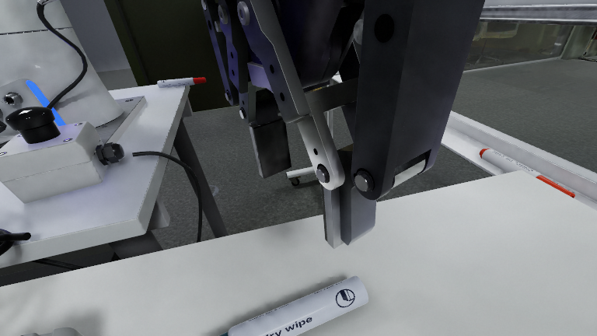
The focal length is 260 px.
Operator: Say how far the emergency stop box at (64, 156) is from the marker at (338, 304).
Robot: It's about 313 mm.
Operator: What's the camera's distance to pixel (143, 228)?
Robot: Around 256 mm.
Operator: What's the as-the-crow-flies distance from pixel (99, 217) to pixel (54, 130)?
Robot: Close to 122 mm.
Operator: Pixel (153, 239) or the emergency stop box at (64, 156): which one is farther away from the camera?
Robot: My answer is pixel (153, 239).
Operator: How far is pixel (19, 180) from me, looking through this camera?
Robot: Around 265 mm.
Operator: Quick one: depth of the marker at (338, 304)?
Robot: Maybe 165 mm.
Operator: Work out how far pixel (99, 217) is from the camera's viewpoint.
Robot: 251 mm from the camera.
